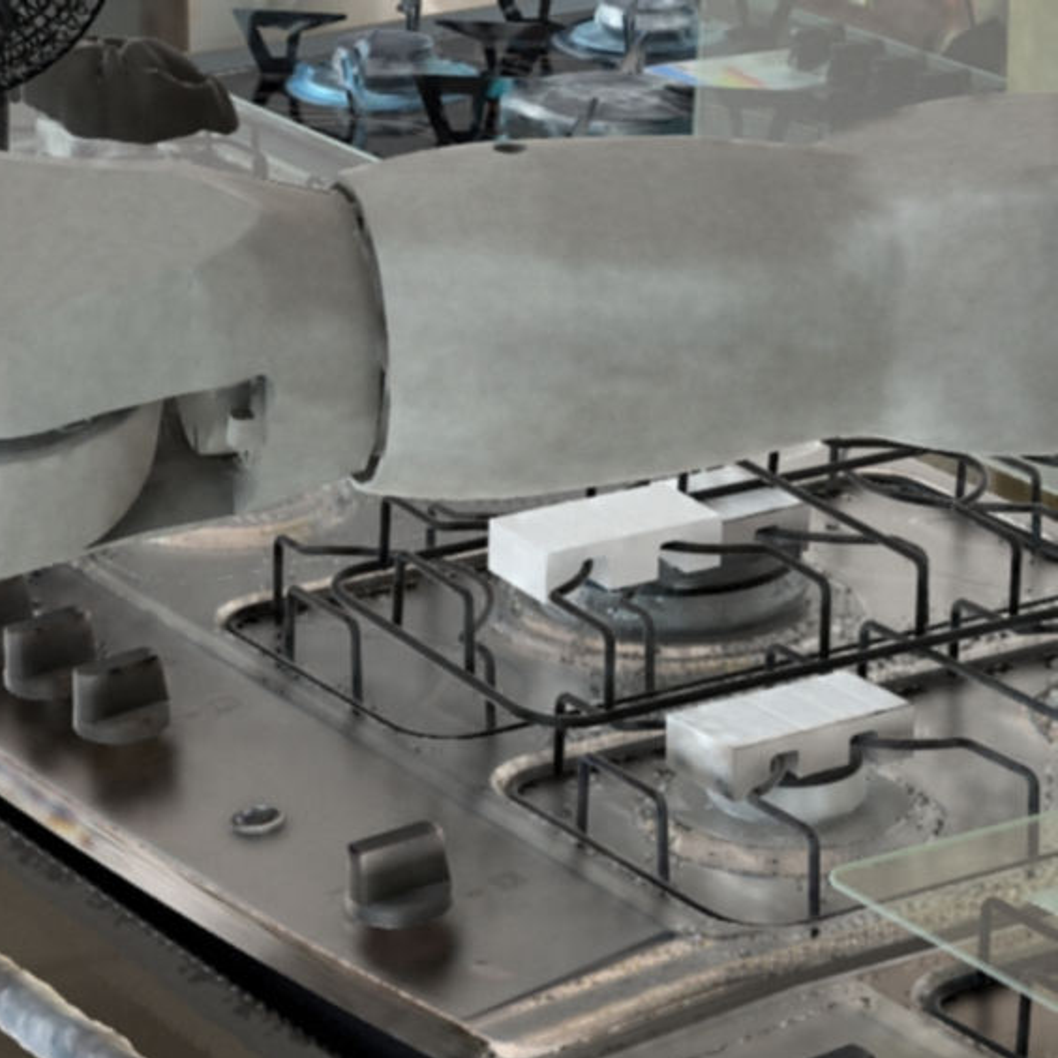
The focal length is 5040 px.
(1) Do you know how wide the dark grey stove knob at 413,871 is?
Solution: Something like 0.04 meters.
